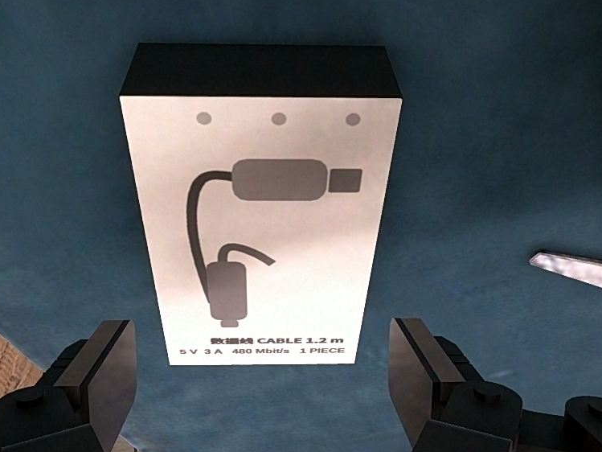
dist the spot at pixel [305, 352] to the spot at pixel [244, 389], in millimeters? approx. 80 millimeters
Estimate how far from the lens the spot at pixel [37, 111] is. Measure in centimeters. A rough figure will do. approx. 16 centimeters
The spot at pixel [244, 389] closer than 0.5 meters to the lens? yes
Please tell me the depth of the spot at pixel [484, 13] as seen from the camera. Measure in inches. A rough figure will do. approx. 6 inches
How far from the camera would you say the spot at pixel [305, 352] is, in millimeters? approx. 204 millimeters
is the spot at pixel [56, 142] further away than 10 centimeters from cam yes
